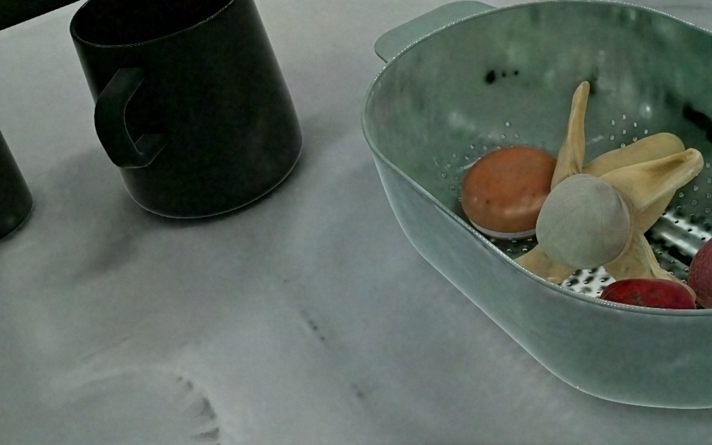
**Question:** Is the camera more than 6 inches away from the banana at x=589, y=213? (yes/no)
**Answer:** Yes

**Question:** Give me the range from the camera to the point at x=230, y=156.
**Answer:** Around 21.8 inches

**Question:** Which has the larger depth value, the point at x=569, y=294 or the point at x=380, y=162?
**Answer:** The point at x=380, y=162

